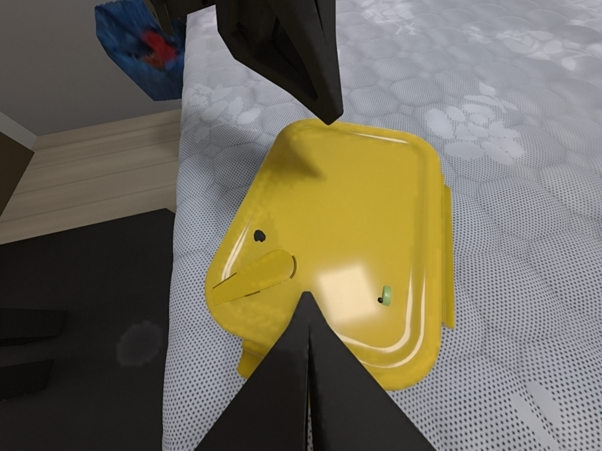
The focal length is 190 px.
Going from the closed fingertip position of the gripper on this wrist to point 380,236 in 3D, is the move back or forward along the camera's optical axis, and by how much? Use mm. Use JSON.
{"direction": "forward", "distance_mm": 24}

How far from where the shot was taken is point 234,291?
0.385ft

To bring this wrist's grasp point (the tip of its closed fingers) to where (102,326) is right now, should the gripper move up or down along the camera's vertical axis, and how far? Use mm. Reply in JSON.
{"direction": "down", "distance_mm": 180}

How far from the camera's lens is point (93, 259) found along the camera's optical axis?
1.606 ft

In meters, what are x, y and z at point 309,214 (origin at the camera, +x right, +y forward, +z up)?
(0.006, 0.141, 0.008)

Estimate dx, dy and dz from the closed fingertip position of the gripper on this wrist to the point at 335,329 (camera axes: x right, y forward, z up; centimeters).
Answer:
(1.6, 0.1, -1.7)

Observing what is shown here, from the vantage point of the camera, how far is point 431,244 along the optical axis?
0.12 meters

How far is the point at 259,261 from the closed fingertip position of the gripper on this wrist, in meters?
0.04

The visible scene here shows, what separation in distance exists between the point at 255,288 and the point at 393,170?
0.14 meters

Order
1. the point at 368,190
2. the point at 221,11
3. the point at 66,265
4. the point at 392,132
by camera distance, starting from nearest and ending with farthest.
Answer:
the point at 221,11 < the point at 368,190 < the point at 392,132 < the point at 66,265

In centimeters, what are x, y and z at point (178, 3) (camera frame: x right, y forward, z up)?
(-6.6, 10.4, 12.1)

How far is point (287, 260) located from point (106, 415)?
52.7 cm

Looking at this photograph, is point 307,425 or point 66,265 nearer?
point 307,425

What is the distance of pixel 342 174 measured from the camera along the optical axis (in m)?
0.16

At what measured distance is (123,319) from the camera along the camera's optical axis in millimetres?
423

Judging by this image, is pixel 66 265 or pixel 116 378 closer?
pixel 116 378

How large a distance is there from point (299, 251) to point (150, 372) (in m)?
0.47

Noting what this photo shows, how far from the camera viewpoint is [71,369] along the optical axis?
385 mm

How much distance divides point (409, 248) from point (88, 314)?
2.151ft

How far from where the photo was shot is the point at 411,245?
0.13 metres

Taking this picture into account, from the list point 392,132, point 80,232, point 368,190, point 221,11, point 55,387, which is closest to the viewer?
point 221,11

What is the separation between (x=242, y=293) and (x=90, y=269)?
24.12 inches

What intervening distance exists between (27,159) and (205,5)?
5.542 ft

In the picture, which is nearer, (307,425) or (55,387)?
(307,425)

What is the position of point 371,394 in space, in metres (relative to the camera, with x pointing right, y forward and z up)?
(0.016, 0.043, -0.038)

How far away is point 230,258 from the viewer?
0.417 ft

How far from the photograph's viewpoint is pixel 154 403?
0.35 metres
